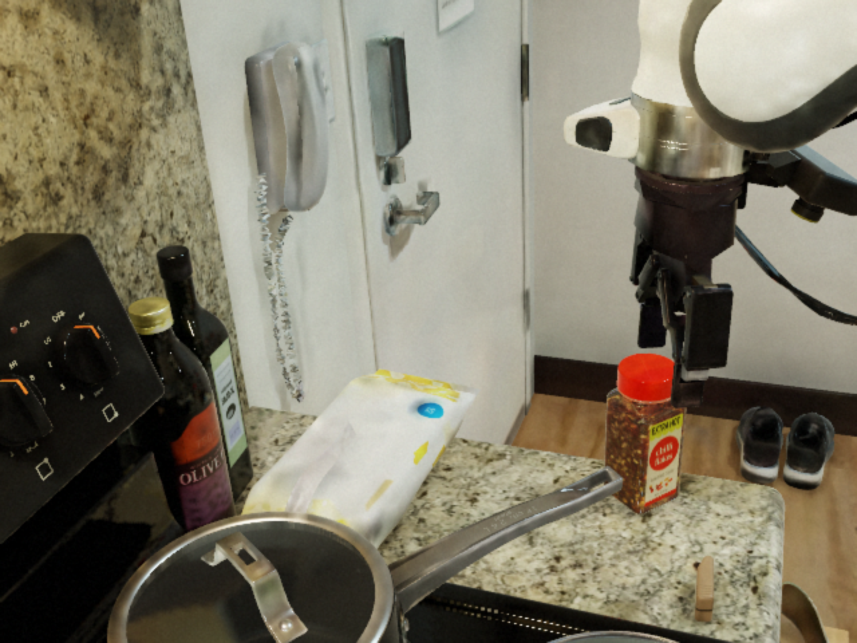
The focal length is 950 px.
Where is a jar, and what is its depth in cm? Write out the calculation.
Position in the image: (648, 444)
Edges: (605, 449), (682, 456)
Size in the image = sqrt((682 - 605)**2 + (456 - 449)**2) = 77 px
Actual size ~ 7.4 cm
Depth = focal length * actual size / size in the image = 950 * 7.4 / 77 = 91.3 cm
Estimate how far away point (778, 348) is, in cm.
243.5
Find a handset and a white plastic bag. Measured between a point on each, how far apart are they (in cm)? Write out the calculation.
Handset: at (304, 117), depth ~ 107.6 cm
White plastic bag: at (348, 461), depth ~ 93.2 cm
Difference in the image plane ~ 37.3 cm
Depth difference = 107.6 - 93.2 = 14.4 cm
Distance = sqrt(difference in the image plane**2 + depth difference**2) = sqrt(37.3**2 + 14.4**2) = 40.0 cm
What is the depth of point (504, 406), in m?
2.38
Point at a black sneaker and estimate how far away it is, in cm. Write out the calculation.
Position in the image: (763, 437)
Edges: (759, 407), (759, 483)
Size in the image = 483 - 407 = 76 px
Actual size ~ 18.4 cm
Depth = focal length * actual size / size in the image = 950 * 18.4 / 76 = 230.0 cm
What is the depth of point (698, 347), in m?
0.64
